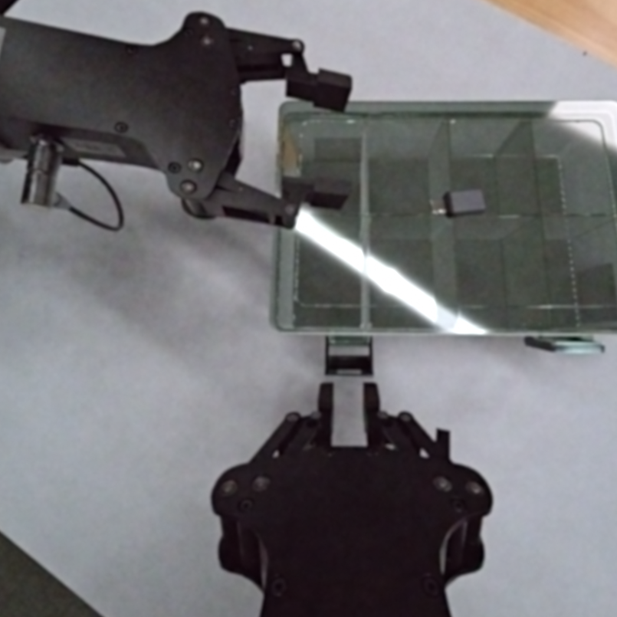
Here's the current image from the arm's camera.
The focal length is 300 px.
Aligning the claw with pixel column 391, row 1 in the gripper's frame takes 1in to the right and 10in up.
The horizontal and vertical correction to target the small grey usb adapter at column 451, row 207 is 2in to the right and 4in up.
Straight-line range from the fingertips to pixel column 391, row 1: 12in.
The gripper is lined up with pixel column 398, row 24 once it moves 2in to the right and 10in up.
